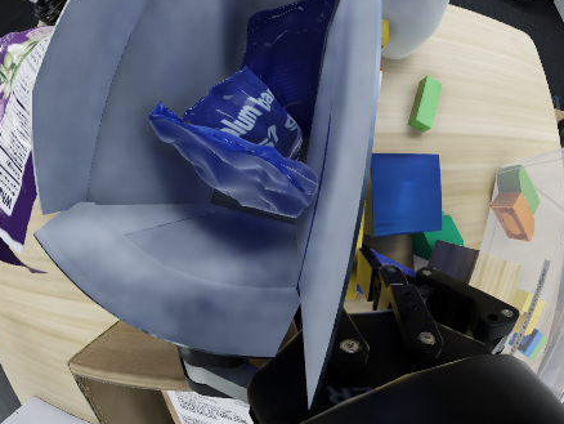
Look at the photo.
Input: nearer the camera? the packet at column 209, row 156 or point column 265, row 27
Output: The packet at column 209, row 156, I think.
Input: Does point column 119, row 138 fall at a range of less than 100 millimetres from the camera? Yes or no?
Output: yes
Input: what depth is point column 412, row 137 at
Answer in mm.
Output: Close to 196 millimetres.
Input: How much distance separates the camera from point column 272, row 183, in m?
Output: About 0.082 metres.
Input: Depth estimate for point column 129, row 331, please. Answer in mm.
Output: Maybe 142 millimetres.
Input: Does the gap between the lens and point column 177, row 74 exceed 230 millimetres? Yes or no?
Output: no
